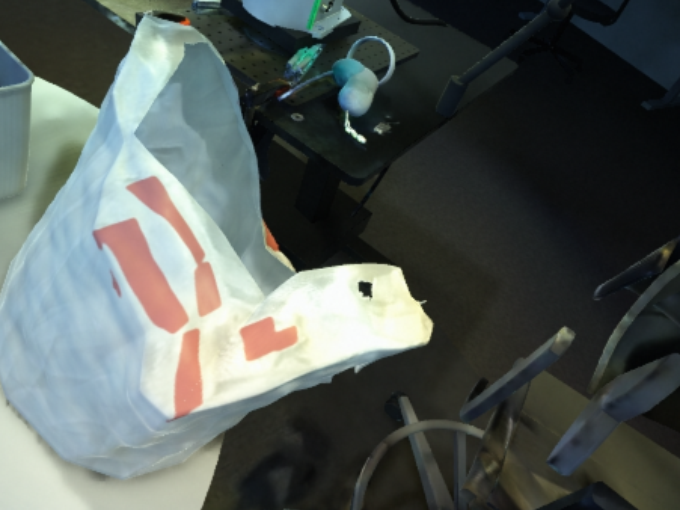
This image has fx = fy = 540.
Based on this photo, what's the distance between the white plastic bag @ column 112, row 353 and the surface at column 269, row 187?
around 124.8 centimeters
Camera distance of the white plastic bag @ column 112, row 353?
around 42.9 centimeters
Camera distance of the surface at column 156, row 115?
around 60.1 centimeters
